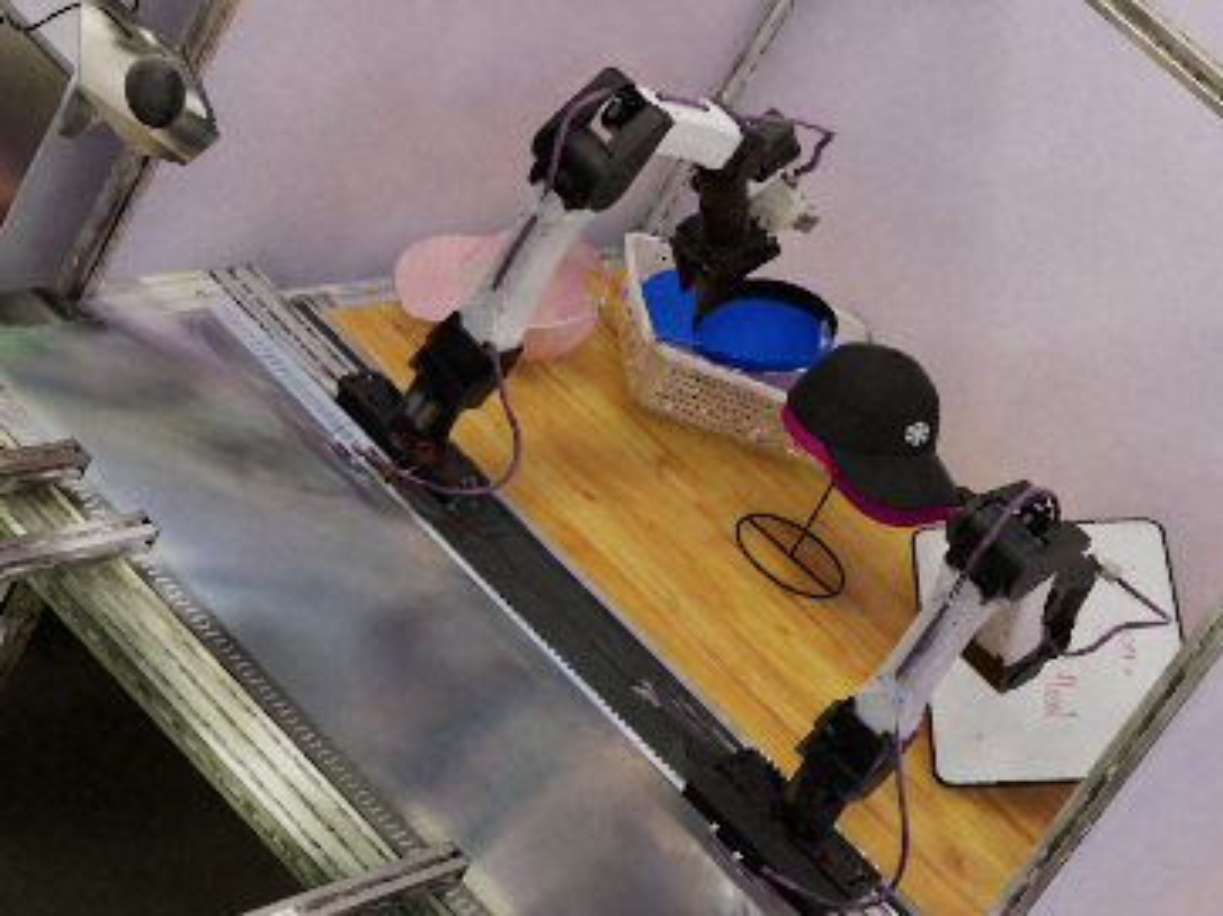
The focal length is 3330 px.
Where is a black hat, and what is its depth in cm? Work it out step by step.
Position in the image: (863, 400)
Edges: (826, 351), (948, 506)
Size in the image = sqrt((948 - 826)^2 + (506 - 351)^2) = 197 px
Actual size ≈ 22.7 cm
Depth = focal length * actual size / size in the image = 3330 * 22.7 / 197 = 383.7 cm
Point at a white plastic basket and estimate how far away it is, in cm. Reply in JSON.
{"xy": [633, 336], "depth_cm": 397.2}
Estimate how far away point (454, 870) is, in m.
3.022
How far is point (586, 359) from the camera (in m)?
3.981
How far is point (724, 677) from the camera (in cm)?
358.5
